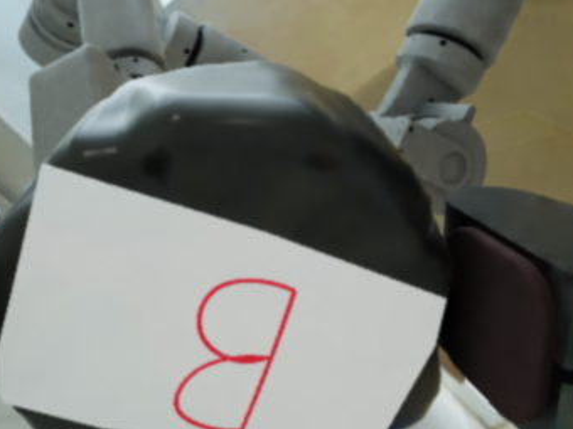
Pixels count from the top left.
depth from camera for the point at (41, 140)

29.1 centimeters.

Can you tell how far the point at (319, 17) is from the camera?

91.6 centimeters.

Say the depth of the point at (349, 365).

10.9 centimeters.

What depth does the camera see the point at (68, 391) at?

10.8 centimeters.

